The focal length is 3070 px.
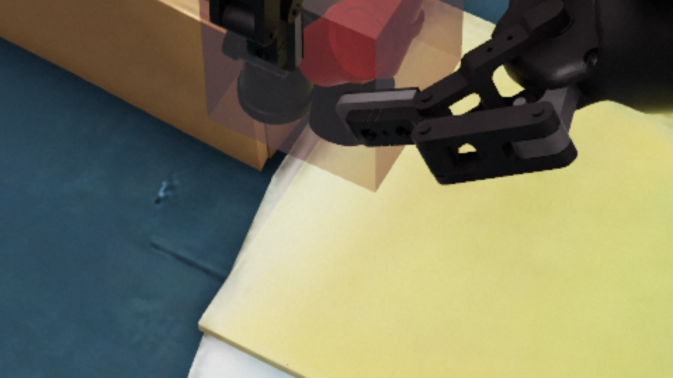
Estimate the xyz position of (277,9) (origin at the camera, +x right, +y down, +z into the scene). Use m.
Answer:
(-0.022, -0.068, 1.158)

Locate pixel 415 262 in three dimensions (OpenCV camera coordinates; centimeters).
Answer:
(3.6, 3.3, 140.3)

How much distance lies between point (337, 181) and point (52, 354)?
0.513 feet

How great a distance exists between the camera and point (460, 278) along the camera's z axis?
1.398 metres

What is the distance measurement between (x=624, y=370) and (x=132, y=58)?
26.8cm

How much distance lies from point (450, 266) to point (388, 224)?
0.036m

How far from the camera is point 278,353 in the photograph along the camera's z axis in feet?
4.517

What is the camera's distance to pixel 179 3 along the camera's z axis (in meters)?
1.357

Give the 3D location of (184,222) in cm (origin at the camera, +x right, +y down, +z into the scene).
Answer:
(-7.1, 1.6, 142.6)

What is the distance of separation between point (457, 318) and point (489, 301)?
1.7 cm

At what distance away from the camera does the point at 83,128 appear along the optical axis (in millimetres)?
1456

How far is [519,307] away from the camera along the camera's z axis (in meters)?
1.389

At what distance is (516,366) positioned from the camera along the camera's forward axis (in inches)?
54.03

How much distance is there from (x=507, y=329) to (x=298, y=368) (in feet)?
0.315

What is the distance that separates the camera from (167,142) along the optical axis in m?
1.451

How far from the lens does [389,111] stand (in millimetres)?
1194

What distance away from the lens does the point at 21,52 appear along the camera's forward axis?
1481 mm
